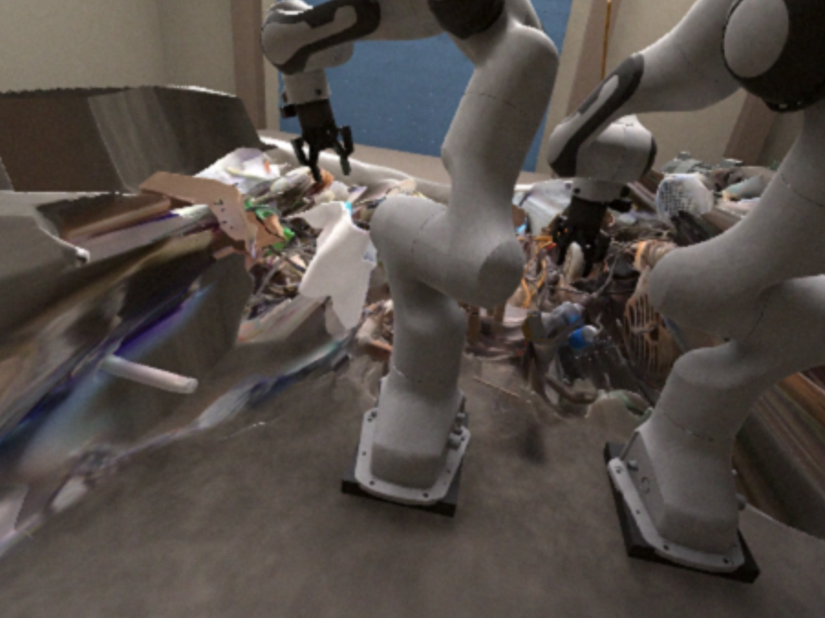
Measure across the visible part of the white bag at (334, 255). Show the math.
Real size ≈ 26.3 cm
Endpoints: (324, 203), (349, 328)
Size in the image = √((349 − 324)² + (328 − 203)²) = 127 px
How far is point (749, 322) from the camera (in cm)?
56.2
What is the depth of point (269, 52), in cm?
79.0
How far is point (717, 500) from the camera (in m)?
0.621
